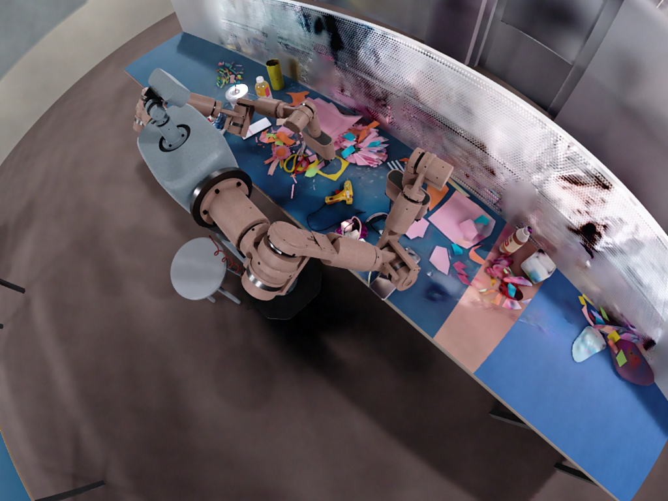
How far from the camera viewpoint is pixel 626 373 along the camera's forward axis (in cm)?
79.2

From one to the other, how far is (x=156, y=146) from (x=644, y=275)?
1580 mm

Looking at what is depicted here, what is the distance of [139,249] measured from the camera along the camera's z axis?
1977 millimetres

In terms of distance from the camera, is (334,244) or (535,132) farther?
(535,132)

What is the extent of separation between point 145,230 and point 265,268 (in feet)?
6.537

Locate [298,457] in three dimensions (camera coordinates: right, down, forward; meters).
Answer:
(-0.205, 1.195, 1.447)

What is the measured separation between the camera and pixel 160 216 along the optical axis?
2.066 metres

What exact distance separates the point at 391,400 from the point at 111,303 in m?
2.079

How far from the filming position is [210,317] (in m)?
1.773

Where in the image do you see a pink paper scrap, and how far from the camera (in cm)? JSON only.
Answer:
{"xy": [440, 261], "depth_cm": 106.4}

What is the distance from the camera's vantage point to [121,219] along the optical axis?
2090 millimetres

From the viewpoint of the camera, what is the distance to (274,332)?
172.6 cm

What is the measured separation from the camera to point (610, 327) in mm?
823

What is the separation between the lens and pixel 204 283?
1.398 metres

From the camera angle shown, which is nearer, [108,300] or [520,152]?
[520,152]

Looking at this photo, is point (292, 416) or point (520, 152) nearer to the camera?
point (520, 152)

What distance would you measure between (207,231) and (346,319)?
1138mm

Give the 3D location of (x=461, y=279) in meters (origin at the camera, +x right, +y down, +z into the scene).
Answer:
(0.468, 0.107, 1.035)
